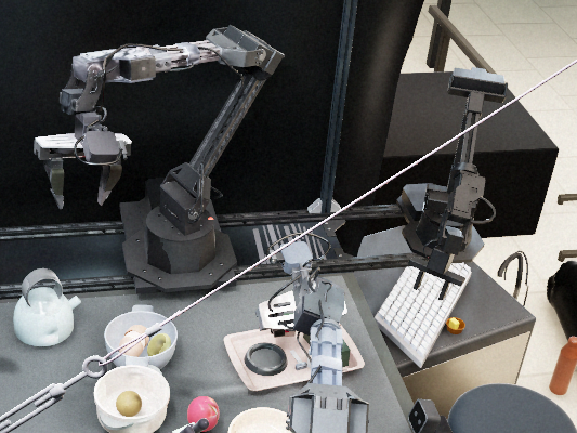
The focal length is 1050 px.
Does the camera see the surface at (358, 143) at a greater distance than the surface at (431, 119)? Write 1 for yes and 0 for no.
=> 0
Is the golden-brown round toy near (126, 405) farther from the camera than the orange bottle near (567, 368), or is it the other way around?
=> The farther one is the orange bottle.
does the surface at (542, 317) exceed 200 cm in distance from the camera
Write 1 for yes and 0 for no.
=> 1
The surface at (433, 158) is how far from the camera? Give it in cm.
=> It's roughly 324 cm from the lens.
